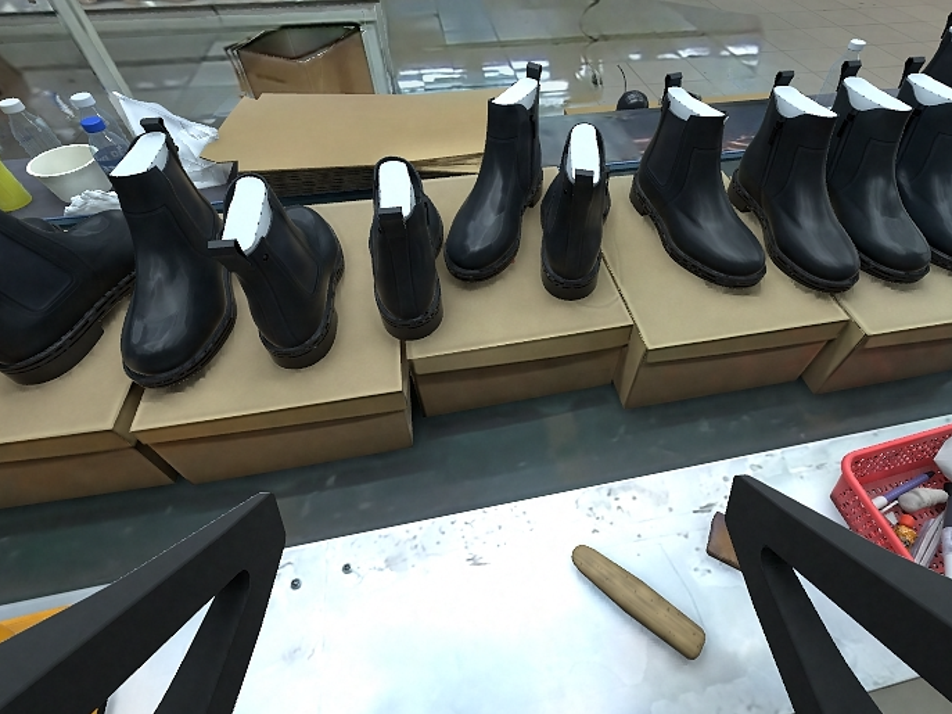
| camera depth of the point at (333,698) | 41 centimeters |
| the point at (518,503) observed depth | 52 centimeters |
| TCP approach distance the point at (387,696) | 17 centimeters |
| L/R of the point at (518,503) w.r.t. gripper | right |
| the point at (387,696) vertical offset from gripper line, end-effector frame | down: 39 centimeters |
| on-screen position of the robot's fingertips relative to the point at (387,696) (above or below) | above |
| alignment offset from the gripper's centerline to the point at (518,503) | right: 1 centimeter, down: 32 centimeters |
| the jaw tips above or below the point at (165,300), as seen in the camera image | below |
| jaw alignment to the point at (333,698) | left: 15 centimeters, down: 39 centimeters |
